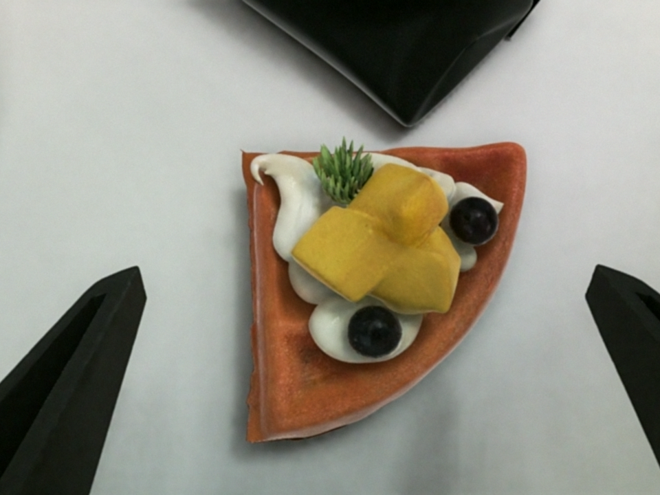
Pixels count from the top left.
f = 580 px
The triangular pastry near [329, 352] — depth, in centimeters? 14.9 cm
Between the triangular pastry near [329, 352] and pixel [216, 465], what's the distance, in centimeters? 6.4 cm
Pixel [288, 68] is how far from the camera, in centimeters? 20.6 cm
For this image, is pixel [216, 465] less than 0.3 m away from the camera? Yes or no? Yes
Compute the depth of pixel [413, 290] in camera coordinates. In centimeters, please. 13.8 cm
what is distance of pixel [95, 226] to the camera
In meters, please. 0.196 m
